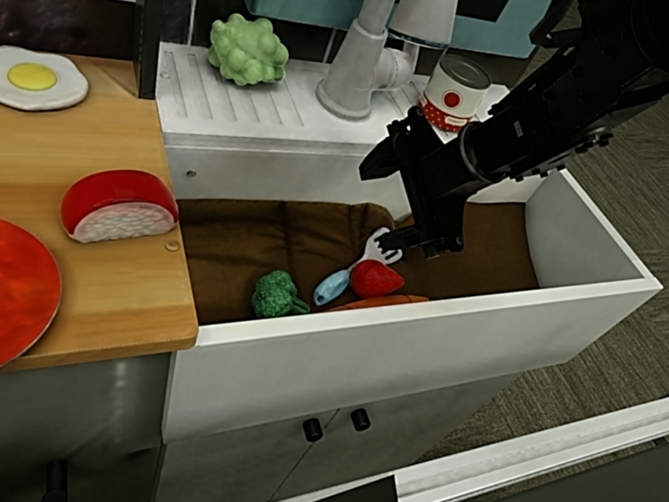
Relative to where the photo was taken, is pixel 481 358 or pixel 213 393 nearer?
pixel 213 393

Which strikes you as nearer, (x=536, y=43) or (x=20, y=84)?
(x=536, y=43)

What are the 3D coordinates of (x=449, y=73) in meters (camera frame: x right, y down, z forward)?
(0.096, -0.149, 0.434)

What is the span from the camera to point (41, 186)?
287 mm

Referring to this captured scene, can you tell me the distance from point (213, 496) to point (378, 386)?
0.983 ft

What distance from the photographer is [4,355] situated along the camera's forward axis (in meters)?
0.214

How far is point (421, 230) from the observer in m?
0.347

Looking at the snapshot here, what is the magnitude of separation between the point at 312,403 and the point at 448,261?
201 mm

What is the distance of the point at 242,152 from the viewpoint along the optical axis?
38.0cm

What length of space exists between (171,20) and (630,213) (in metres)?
1.633

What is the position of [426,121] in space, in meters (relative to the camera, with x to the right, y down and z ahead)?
(0.063, -0.089, 0.354)

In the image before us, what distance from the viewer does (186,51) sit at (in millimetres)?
416

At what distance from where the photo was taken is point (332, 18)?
40.7 cm

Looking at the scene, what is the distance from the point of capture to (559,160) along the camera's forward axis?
0.283m

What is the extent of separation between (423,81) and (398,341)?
29.0 centimetres

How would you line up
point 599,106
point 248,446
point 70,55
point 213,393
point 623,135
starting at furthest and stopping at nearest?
point 623,135
point 248,446
point 70,55
point 213,393
point 599,106

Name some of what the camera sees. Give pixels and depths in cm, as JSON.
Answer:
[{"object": "light green bumpy food", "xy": [250, 43], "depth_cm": 38.6}, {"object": "grey faucet", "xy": [350, 79], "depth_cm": 41.2}, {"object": "red fruit", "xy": [372, 280], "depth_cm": 42.6}]

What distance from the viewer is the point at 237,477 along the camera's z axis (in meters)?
0.553
